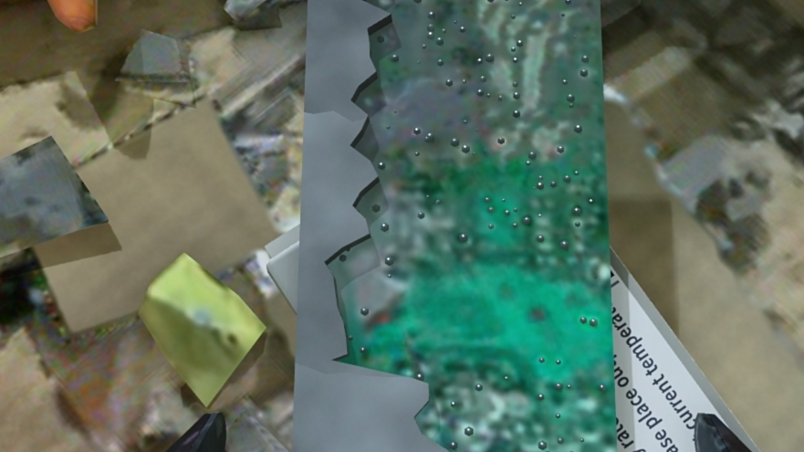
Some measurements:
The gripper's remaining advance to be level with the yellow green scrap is 4 centimetres.
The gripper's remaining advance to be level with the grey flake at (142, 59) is 9 centimetres.
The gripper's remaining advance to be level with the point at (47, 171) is 7 centimetres.
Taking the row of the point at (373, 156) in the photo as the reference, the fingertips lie below it.
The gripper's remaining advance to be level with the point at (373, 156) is 4 centimetres.
